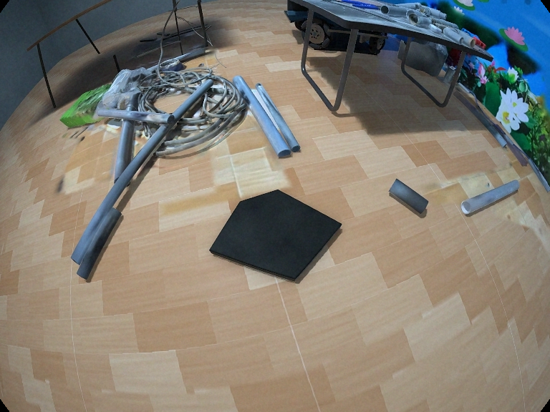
i need the depth for the grey-blue pipe @ <276, 142>
Round it. -> 50 cm
The grey coiled hose @ <220, 115> or the clear plastic bag @ <126, 81>: which one is farther away from the camera? -> the clear plastic bag
Okay, pixel <224, 252> versus the thin grey pipe @ <270, 103>: which one's closer to the camera? -> pixel <224, 252>
Which has the larger distance to the camera, pixel <268, 129> or pixel <258, 248>? -> pixel <268, 129>
Relative to the camera, is pixel <431, 59> nearer than pixel <455, 36>? Reply YES or NO. -> NO
